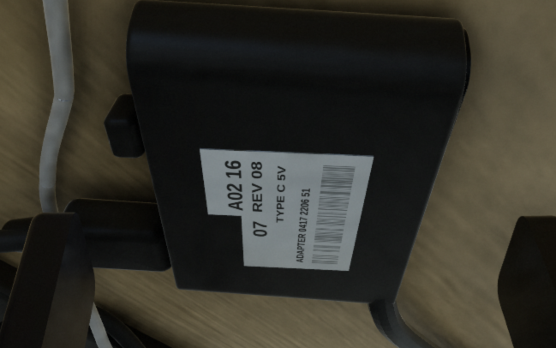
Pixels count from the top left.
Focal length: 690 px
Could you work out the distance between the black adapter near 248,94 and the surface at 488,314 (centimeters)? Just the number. 13.6
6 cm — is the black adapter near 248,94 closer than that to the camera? No
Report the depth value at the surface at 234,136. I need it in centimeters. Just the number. 11.9
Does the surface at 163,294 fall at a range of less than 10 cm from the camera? No
